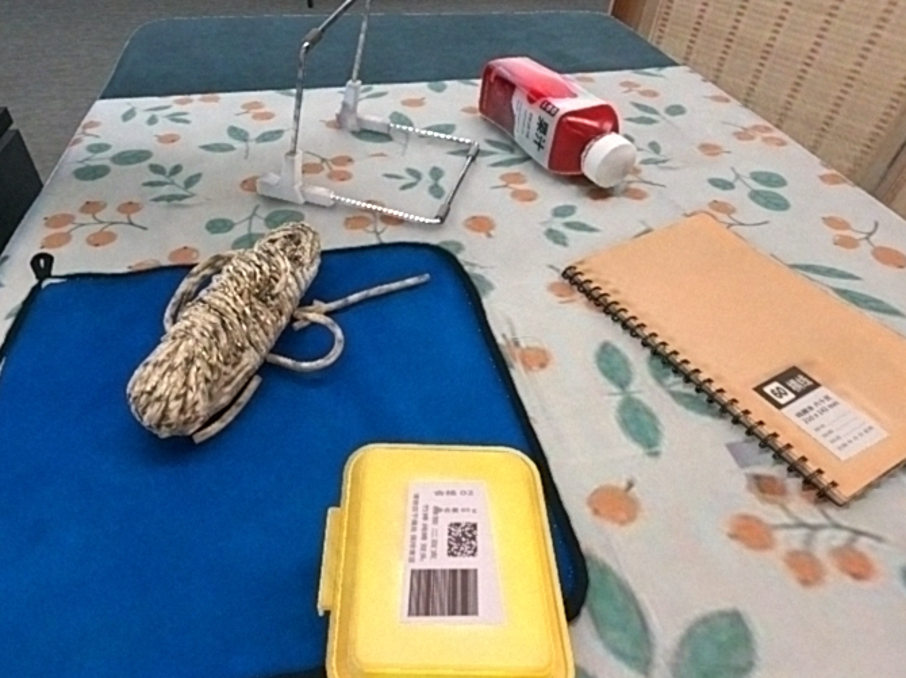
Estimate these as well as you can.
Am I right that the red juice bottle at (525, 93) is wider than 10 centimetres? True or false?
false
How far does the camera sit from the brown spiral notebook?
roughly 37.5 centimetres
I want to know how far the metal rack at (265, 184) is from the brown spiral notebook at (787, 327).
roughly 39.2 centimetres
